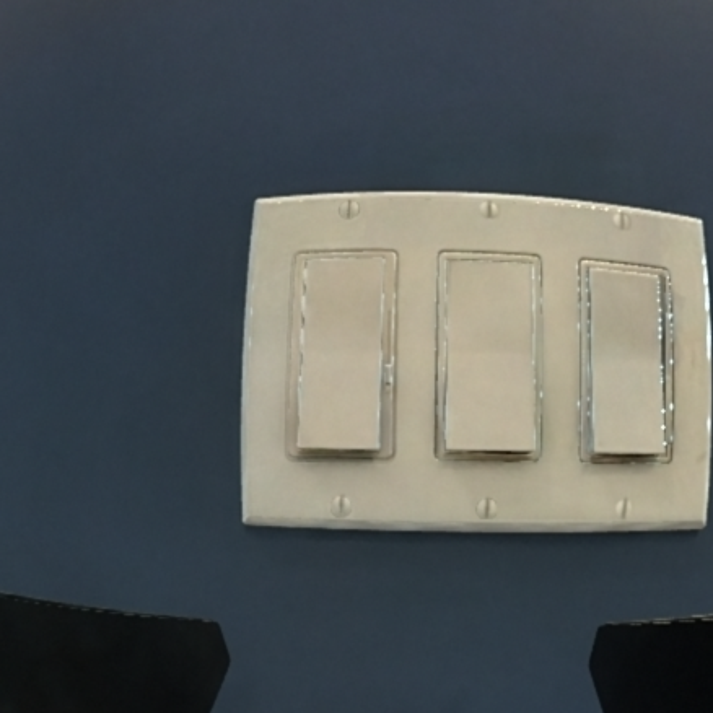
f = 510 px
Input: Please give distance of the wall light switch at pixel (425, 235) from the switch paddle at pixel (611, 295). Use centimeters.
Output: Best guess: 6.3 centimetres.
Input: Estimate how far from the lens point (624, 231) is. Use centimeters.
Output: 15.4 centimetres, roughly.
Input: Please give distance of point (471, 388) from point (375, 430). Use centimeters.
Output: Looks like 3.2 centimetres.
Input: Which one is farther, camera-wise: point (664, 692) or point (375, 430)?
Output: I think point (375, 430).
